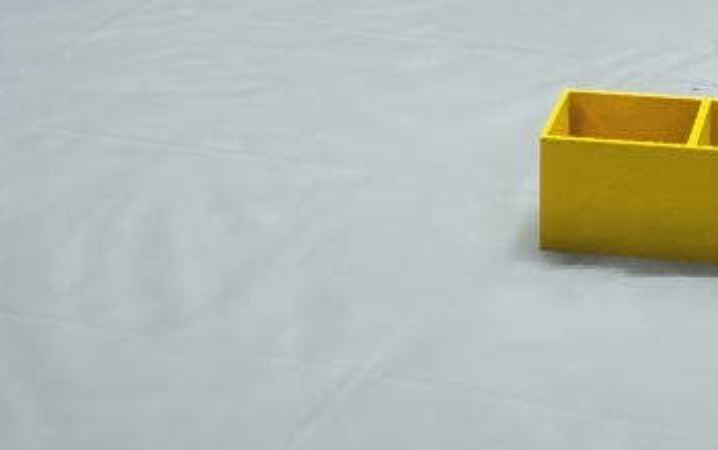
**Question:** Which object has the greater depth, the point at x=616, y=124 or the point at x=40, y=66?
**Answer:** the point at x=40, y=66

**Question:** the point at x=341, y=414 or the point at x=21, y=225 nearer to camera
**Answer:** the point at x=341, y=414

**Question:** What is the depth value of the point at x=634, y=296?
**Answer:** about 73.8 cm

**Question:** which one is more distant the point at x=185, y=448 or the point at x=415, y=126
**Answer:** the point at x=415, y=126

